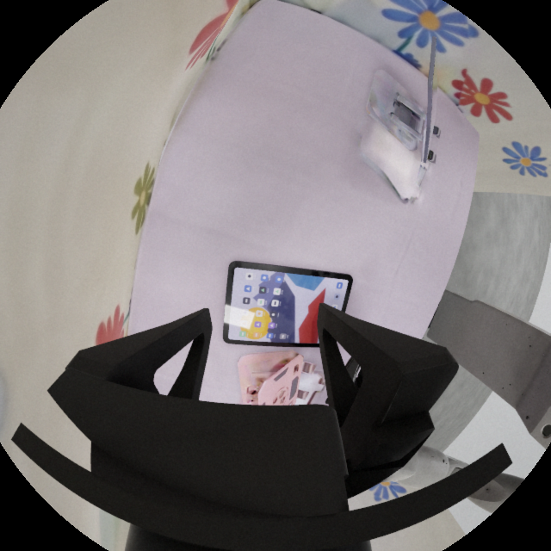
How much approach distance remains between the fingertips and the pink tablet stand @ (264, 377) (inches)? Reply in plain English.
Around 6 inches to go.

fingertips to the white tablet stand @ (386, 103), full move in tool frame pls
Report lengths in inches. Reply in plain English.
Estimate: 8 inches to the right, 9 inches up and 11 inches forward.

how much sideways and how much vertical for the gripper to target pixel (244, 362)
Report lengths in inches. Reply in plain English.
2 inches to the left and 9 inches down in the gripper's frame.

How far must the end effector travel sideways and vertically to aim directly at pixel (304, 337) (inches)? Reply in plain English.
That's 2 inches to the right and 7 inches down.

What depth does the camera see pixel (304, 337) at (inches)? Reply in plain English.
Looks like 15 inches.

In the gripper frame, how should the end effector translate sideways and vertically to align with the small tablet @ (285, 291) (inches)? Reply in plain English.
To line the gripper up with the small tablet @ (285, 291) in its own frame, it should move 1 inch to the right and 4 inches down.

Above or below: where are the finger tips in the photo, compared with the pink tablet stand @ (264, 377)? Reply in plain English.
The finger tips appear above the pink tablet stand @ (264, 377) in the photo.

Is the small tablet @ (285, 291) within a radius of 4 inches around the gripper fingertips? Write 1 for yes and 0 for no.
0

